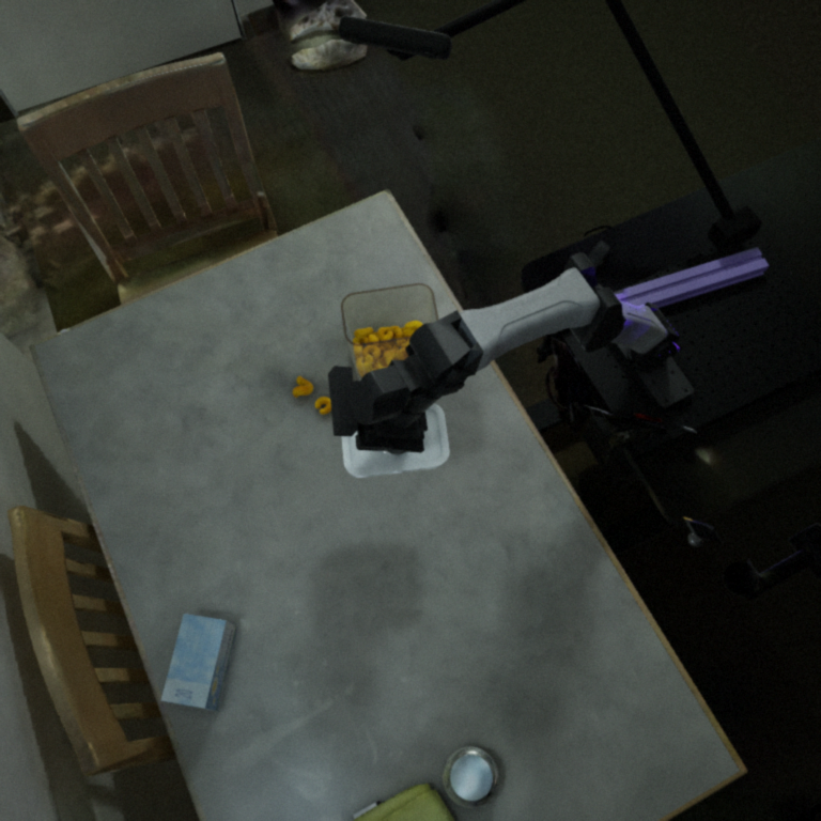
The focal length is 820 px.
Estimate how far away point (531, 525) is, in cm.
137.1
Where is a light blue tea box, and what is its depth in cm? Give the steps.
Location: (184, 679)
Opposite edges: (189, 706), (210, 618)
Size in pixels = √((210 - 189)² + (706 - 618)²) = 90 px
True size ≈ 12.8 cm
Distance from the camera = focal length × true size / size in pixels = 820 × 12.8 / 90 = 116.6 cm
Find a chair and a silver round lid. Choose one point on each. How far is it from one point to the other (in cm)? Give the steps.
Chair: pixel (58, 664), depth ≈ 118.5 cm
Silver round lid: pixel (475, 777), depth ≈ 116.6 cm
Difference across the image ≈ 62.1 cm
Depth difference = 118.5 - 116.6 = 1.9 cm
Straight-line distance = √(difference across the image² + depth difference²) = √(62.1² + 1.9²) = 62.1 cm
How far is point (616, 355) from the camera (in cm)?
148.6
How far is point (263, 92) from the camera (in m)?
2.75
